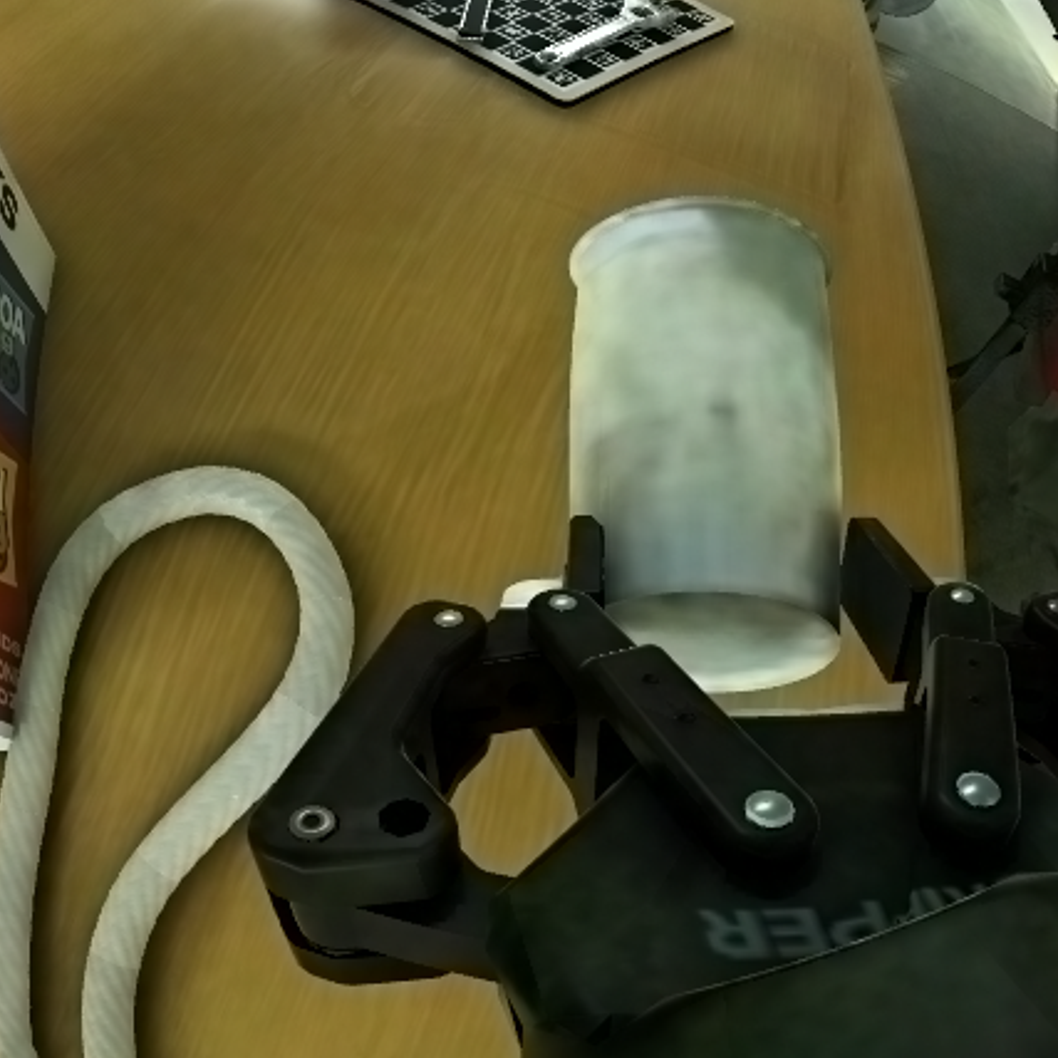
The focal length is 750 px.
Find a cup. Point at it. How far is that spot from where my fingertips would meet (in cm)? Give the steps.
Where the fingertips would meet: at (721, 543), depth: about 17.2 cm
Cup: at (754, 563), depth: about 13.9 cm
Forward = object depth - fingertip depth = 13.9 - 17.2 = -3.3 cm
Right of the fingertips: about -0.1 cm
Down from the fingertips: about 0.0 cm
Straight-line distance = sqrt(forward^2 + right^2 + down^2) = sqrt((-3.3)^2 + (-0.1)^2 + 0.0^2) = 3.3 cm
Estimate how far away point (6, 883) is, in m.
0.168
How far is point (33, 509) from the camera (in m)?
0.248
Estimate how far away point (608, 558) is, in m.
0.151
